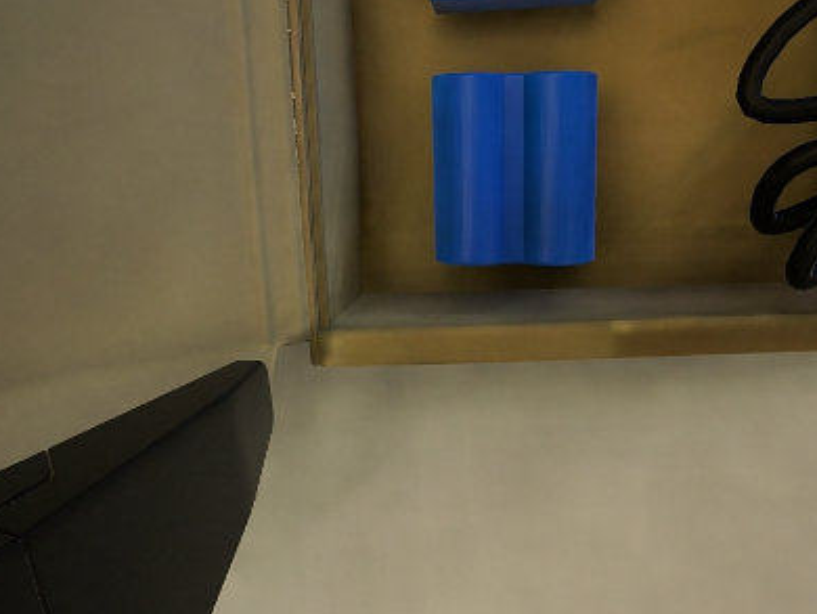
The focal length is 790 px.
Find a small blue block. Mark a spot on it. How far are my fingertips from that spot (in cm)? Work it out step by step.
Where the fingertips would meet: at (550, 393), depth ≈ 11.3 cm
Small blue block: at (522, 158), depth ≈ 16.1 cm
Ahead = object depth - fingertip depth = 16.1 - 11.3 = 4.8 cm
Right of the fingertips ≈ -0.1 cm
Down from the fingertips ≈ -4.3 cm
Straight-line distance = √(ahead² + right² + down²) = √(4.8² + (-0.1)² + (-4.3)²) = 6.4 cm
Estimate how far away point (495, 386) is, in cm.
20.7
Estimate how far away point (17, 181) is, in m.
0.122
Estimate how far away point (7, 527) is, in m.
0.063
